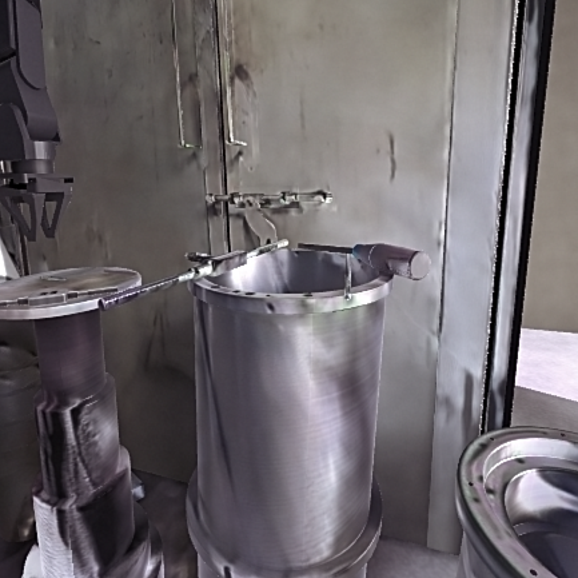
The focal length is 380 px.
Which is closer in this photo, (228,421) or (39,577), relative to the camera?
(228,421)

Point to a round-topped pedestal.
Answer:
(72, 557)

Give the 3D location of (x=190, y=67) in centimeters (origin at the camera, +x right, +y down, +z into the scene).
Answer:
(-19.9, -44.5, 70.1)

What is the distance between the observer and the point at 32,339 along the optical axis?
0.802 m

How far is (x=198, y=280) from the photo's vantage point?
495 millimetres

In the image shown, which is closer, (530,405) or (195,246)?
(195,246)

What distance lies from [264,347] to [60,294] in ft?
0.945

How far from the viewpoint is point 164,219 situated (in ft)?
2.705

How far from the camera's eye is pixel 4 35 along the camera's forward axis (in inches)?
19.08

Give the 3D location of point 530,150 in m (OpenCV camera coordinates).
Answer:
(0.383, -0.226, 0.607)

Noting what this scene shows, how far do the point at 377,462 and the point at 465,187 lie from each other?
1.941 ft

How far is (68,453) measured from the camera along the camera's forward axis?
2.032 ft

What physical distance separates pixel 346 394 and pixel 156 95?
681 millimetres

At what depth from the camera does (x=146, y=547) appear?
0.758m

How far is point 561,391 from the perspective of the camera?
58.45 inches

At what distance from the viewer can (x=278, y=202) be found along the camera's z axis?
74.2 centimetres

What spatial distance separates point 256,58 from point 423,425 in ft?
2.578

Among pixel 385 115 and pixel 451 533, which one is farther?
pixel 451 533
